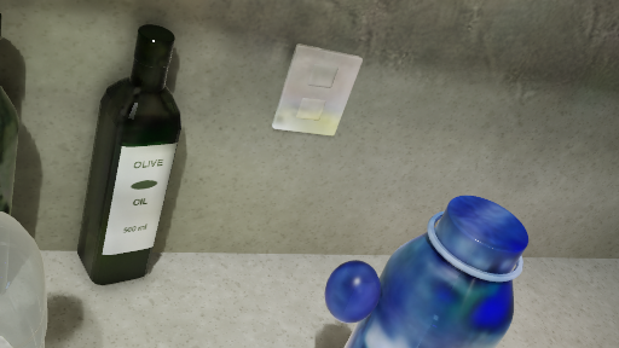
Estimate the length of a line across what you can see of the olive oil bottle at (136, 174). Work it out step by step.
Real size: about 7.5 cm
Edges: (89, 167), (168, 180)
Size in the image = sqrt((168 - 89)^2 + (180 - 167)^2) = 80 px
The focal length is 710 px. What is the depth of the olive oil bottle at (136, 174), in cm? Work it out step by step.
Depth = focal length * real size / size in the image = 710 * 7.5 / 80 = 66.6 cm
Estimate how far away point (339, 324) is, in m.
0.753
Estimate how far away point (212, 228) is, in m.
0.762
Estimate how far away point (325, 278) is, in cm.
80.7
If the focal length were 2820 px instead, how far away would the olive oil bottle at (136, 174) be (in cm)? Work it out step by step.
Depth = focal length * real size / size in the image = 2820 * 7.5 / 80 = 264.4 cm
